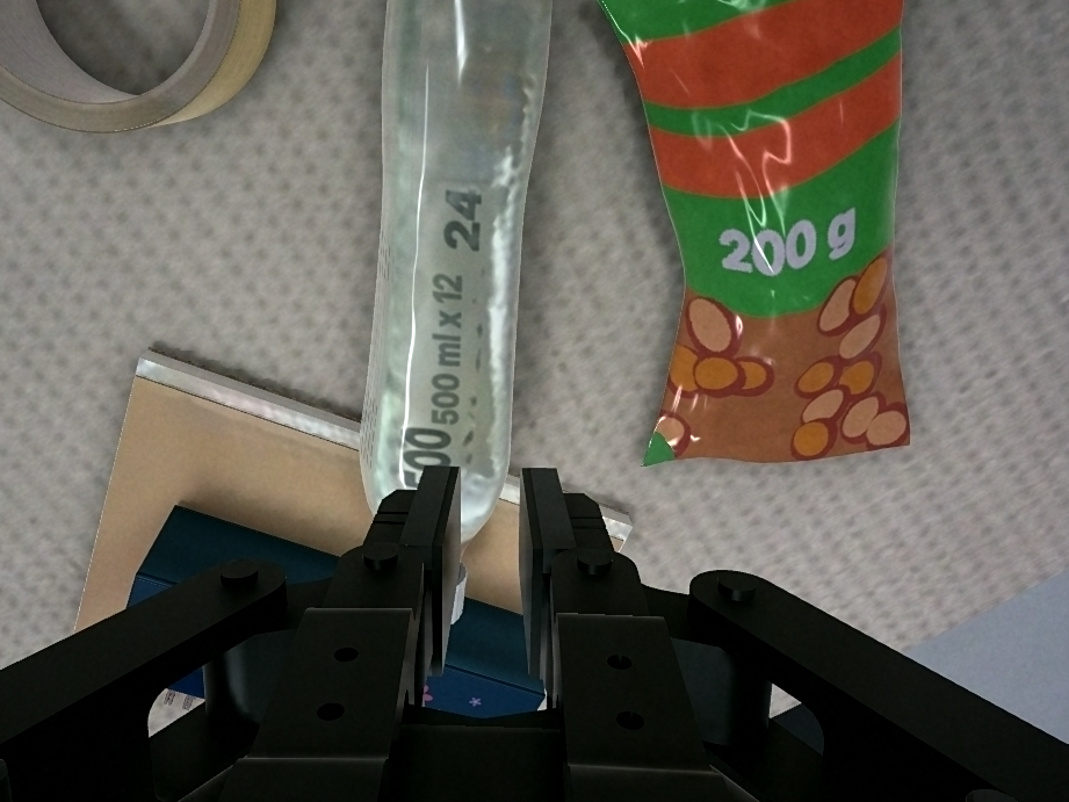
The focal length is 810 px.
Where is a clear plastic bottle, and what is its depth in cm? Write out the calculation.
Position in the image: (471, 215)
Edge pixels: (379, 237), (520, 249)
Size in the image = √((520 - 379)² + (249 - 237)²) = 142 px
Actual size ≈ 4.7 cm
Depth = focal length × actual size / size in the image = 810 × 4.7 / 142 = 26.8 cm
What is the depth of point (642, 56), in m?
0.275
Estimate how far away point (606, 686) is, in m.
0.079
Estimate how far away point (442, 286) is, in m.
0.256
